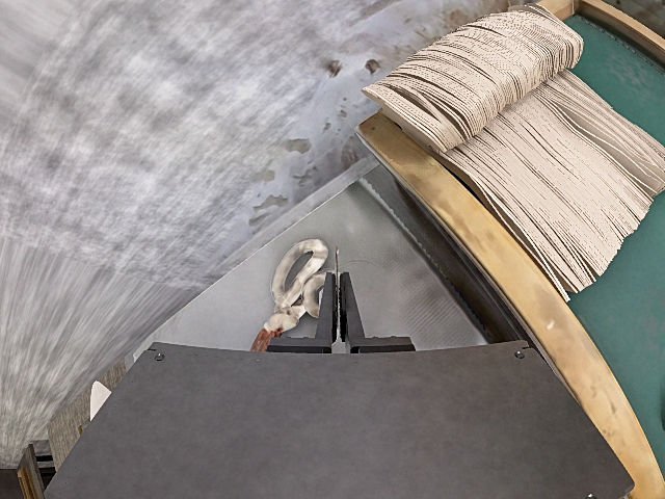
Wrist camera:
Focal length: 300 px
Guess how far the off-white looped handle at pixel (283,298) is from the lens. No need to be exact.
The depth is 32 centimetres.
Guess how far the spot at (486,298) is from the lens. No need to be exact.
The depth is 24 centimetres.
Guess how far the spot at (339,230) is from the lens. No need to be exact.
The depth is 33 centimetres.
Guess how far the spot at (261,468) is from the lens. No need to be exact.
The depth is 6 centimetres.
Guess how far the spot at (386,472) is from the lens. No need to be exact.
The depth is 6 centimetres.
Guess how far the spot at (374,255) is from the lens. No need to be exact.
The depth is 31 centimetres.
